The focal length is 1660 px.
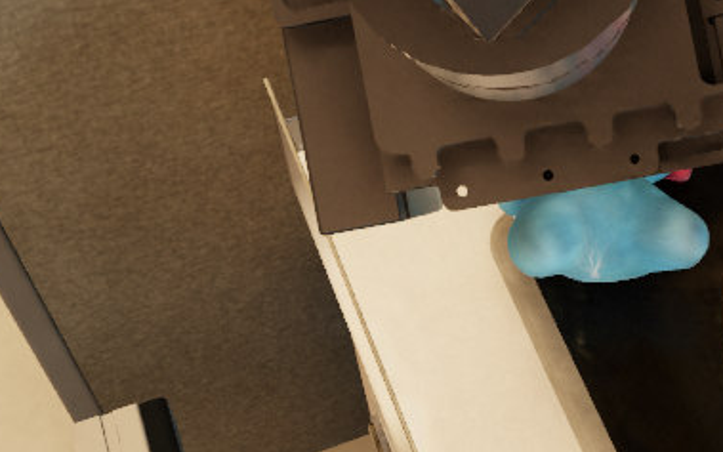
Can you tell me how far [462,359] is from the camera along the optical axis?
0.499m

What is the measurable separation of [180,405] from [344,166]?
57.9cm

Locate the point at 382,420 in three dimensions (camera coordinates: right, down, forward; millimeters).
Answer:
(7, 67, 576)

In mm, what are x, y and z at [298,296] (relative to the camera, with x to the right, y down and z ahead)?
(-35, 39, 911)

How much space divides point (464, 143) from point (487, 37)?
0.140 meters

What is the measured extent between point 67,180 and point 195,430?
10.64 inches

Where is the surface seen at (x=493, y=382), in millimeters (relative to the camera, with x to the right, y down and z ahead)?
(39, 46, 494)

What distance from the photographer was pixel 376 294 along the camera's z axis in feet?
1.689

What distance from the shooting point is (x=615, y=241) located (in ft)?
1.569

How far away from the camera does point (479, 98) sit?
0.376 metres

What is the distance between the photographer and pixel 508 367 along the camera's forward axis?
0.496m

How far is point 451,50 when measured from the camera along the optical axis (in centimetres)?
27.4

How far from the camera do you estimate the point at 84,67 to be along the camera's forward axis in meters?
0.708

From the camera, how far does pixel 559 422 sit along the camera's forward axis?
0.485 meters

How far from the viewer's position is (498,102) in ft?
1.232
